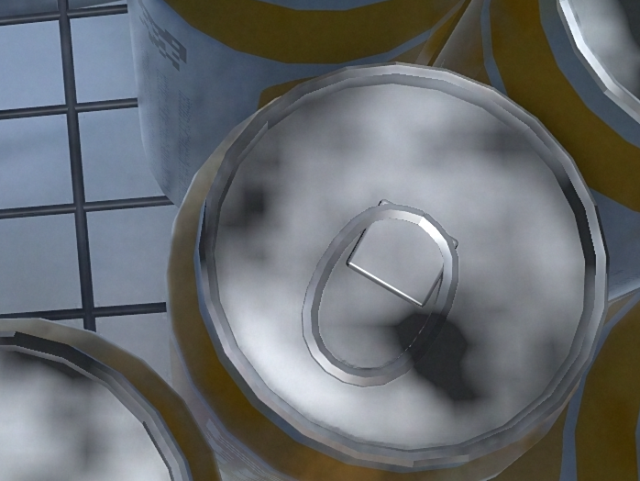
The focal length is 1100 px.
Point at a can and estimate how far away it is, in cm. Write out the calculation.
Position in the image: (306, 251)
Opposite edges: (165, 271), (608, 271)
Apparent size = 608 − 165 = 443 px
True size ≈ 6.1 cm
Distance = focal length × true size ÷ apparent size = 1100 × 6.1 ÷ 443 = 15.1 cm
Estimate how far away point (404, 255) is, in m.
0.149
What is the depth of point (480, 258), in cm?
15.1
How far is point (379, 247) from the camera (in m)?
0.150
